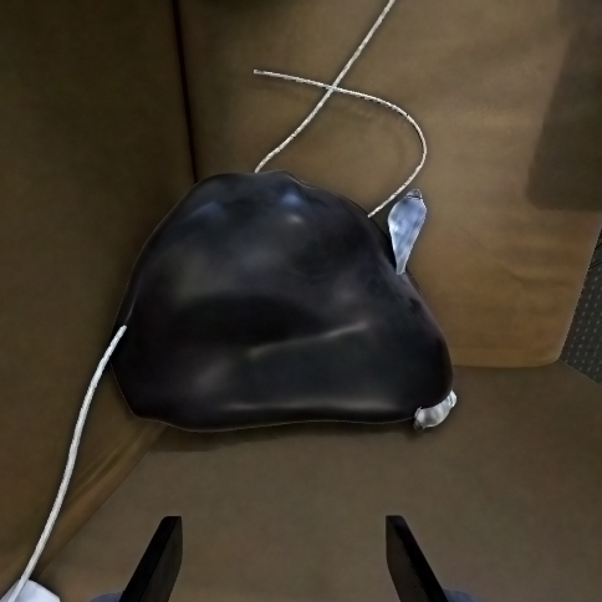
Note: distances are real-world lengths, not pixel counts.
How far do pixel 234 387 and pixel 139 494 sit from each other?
0.372 feet

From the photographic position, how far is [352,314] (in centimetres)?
27.4

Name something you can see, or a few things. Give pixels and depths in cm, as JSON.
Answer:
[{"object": "white cable", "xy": [31, 565], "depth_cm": 14.8}]

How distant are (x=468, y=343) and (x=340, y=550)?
0.289 m

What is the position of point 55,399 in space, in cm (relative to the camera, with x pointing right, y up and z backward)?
(-16.2, -6.3, -16.5)

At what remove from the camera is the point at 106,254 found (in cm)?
18.6

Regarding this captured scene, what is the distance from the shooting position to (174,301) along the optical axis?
8.39 inches

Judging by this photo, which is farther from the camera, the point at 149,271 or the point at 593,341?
the point at 593,341

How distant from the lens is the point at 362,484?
234 mm

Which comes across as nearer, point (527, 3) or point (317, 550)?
point (317, 550)

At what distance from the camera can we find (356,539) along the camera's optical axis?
19.9 cm

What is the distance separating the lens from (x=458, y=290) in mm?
342

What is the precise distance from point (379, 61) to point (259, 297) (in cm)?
27.2

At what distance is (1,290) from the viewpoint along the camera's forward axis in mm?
131

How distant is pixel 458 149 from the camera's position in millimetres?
288

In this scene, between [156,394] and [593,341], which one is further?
[593,341]

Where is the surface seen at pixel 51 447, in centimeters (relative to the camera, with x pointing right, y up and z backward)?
(-16.5, -9.5, -16.8)

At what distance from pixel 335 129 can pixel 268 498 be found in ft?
1.193
